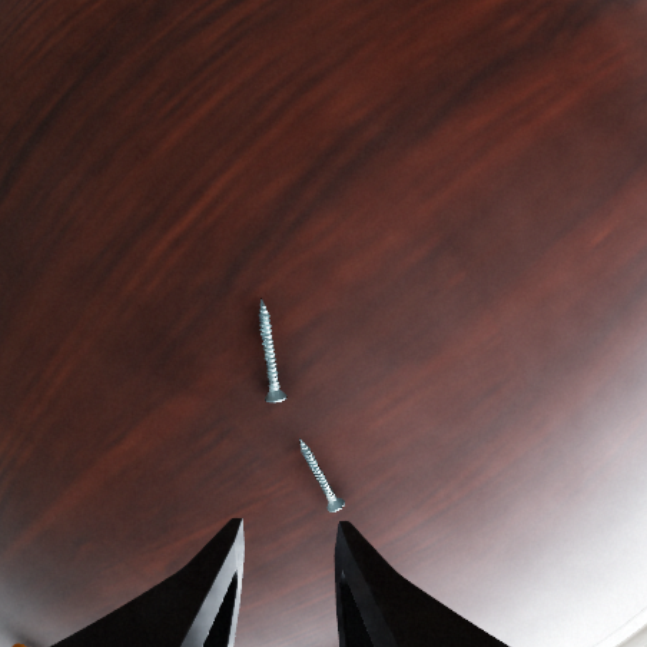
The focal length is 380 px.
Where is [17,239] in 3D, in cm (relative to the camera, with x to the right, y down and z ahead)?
(-11.5, -3.6, 11.2)

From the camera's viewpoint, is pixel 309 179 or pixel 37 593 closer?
pixel 309 179

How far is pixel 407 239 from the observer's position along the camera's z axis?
12.3 cm

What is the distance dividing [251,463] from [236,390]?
0.032 m

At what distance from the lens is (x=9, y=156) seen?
0.104m

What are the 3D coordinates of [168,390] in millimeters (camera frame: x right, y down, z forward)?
(-57, 24, 130)

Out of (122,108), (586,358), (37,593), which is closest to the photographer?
(122,108)

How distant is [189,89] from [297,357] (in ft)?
0.325

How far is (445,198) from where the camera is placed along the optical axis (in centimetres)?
12.1

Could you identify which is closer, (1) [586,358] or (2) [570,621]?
(1) [586,358]

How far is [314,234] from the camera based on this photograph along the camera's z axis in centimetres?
12.1

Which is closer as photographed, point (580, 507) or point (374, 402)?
point (374, 402)

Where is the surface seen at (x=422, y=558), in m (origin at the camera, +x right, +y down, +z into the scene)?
(0.052, 0.113, 0.159)

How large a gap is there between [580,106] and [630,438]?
0.523ft

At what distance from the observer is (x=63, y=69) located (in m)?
0.098

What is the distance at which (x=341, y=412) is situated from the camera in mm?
137

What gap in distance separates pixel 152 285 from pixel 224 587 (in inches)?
3.80

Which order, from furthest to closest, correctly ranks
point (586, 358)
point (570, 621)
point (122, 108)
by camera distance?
point (570, 621) → point (586, 358) → point (122, 108)

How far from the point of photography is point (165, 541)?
149mm

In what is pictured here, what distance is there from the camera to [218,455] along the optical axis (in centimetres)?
13.8

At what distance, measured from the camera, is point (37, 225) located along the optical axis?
0.112 metres

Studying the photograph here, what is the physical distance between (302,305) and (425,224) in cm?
4.9
